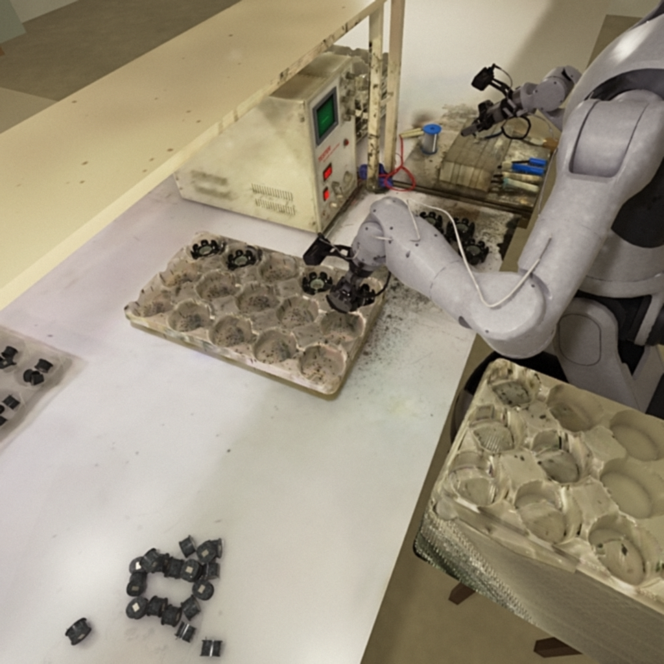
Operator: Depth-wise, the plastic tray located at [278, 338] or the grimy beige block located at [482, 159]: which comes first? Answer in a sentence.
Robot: The plastic tray is closer to the camera.
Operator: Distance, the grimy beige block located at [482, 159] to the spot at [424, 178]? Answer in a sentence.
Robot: The distance is about 19.6 cm.
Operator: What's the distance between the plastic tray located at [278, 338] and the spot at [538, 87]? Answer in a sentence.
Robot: The distance is about 89.1 cm.
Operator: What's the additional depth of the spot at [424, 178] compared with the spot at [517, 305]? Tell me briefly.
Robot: 94.3 cm, approximately.
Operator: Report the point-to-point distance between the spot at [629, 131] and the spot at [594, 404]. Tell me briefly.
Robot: About 53.8 cm.
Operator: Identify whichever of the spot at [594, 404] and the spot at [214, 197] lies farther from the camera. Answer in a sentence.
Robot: The more distant is the spot at [214, 197].
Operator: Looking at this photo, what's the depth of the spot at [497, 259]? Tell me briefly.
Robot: Depth: 124.9 cm.
